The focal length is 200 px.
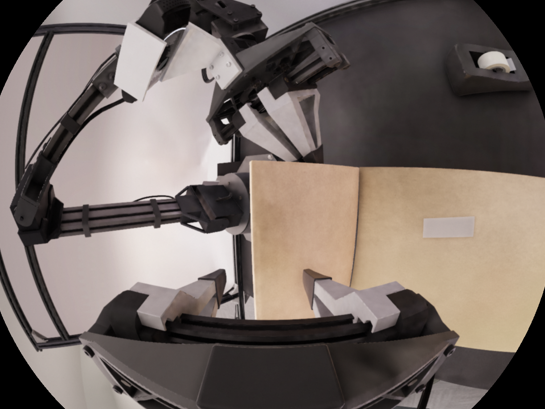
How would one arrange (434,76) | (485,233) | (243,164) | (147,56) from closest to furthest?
(147,56) < (485,233) < (434,76) < (243,164)

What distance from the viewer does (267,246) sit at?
14.8 cm

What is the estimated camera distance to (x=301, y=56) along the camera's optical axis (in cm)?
14.8

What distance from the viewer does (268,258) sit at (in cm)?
15.0

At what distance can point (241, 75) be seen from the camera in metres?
0.130

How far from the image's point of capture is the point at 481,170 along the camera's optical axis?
0.550ft

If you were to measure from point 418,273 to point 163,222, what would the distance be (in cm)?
34.5

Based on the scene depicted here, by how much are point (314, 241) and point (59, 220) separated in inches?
12.68

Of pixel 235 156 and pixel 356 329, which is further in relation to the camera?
pixel 235 156

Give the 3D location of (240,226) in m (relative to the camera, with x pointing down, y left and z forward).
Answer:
(0.042, 0.060, 0.371)

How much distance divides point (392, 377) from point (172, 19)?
0.165 m

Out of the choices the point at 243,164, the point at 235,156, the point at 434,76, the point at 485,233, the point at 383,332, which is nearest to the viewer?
the point at 383,332

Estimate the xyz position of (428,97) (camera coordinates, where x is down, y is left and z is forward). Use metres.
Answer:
(-0.162, -0.240, 0.209)

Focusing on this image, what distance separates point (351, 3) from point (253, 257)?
0.477m

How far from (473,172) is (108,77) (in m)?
0.342

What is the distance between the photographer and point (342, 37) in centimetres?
28.2

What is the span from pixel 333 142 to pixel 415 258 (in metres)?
0.249

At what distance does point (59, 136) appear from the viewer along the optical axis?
10.7 cm

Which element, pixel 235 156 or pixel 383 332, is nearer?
pixel 383 332

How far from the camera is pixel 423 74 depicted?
0.664 feet

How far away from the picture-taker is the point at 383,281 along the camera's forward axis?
185mm

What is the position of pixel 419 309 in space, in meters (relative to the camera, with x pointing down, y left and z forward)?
(0.040, -0.057, 0.055)

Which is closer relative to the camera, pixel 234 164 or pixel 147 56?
pixel 147 56
